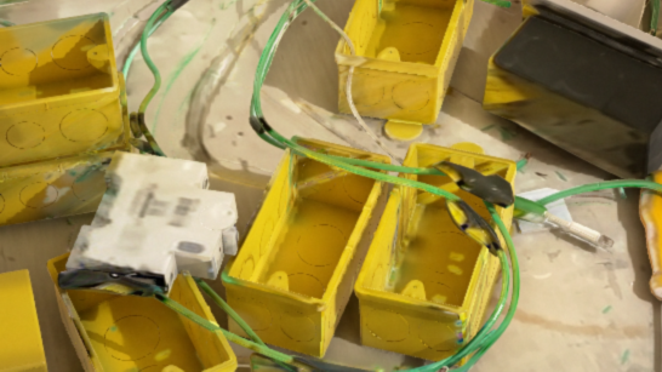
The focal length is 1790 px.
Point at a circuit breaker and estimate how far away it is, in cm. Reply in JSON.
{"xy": [135, 240], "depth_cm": 87.0}
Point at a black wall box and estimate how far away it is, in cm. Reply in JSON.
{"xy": [643, 98], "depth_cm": 92.7}
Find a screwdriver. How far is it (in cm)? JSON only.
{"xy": [656, 217], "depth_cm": 92.9}
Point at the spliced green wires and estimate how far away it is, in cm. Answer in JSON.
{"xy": [466, 212], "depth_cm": 88.3}
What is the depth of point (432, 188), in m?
0.898
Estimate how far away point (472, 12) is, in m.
1.063
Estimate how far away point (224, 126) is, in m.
1.007
